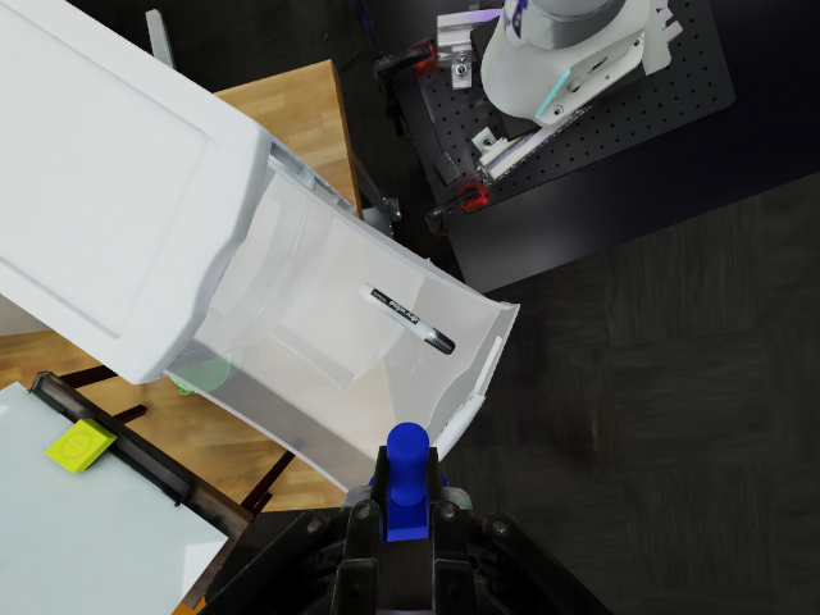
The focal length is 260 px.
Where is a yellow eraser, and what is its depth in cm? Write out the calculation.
Position in the image: (73, 454)
Endpoints: (67, 431), (96, 459)
Apparent span = √((96 - 67)² + (459 - 431)²) = 40 px
Real span ≈ 5.4 cm
Depth = focal length × real span / apparent span = 260 × 5.4 / 40 = 35.1 cm
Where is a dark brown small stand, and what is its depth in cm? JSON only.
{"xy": [219, 511], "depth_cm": 39.2}
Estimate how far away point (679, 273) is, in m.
1.109
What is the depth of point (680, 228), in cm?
109.1
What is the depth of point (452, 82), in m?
0.449
